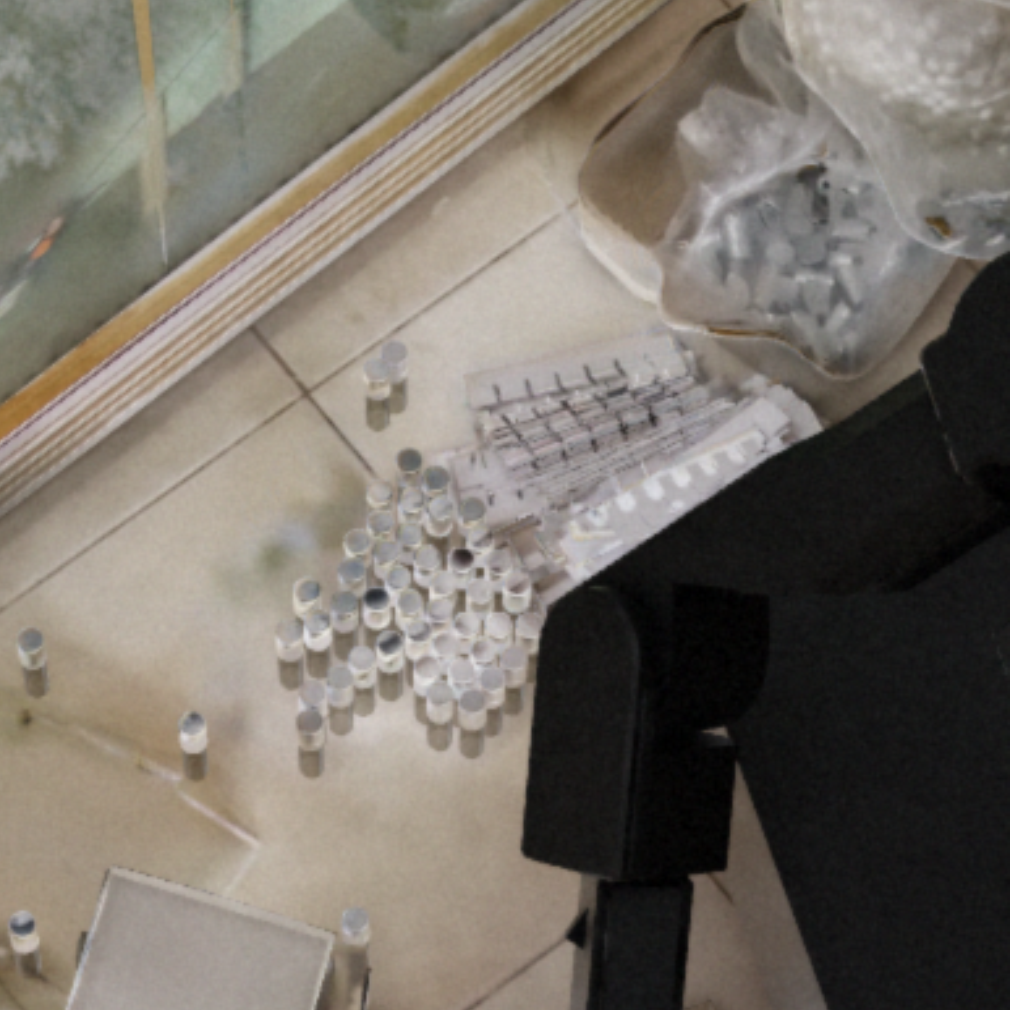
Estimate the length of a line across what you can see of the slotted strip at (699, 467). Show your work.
Actual size ≈ 13.8 cm
Edge pixels: (612, 531), (779, 410)
Size in the image = √((779 - 612)² + (531 - 410)²) = 206 px
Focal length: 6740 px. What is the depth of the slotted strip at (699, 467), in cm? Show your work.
Depth = focal length × actual size / size in the image = 6740 × 13.8 / 206 = 451.5 cm
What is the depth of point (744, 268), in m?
4.429
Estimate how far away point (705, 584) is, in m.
3.850
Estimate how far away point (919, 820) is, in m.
4.036
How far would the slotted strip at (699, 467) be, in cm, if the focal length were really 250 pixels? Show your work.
Depth = focal length × actual size / size in the image = 250 × 13.8 / 206 = 16.7 cm
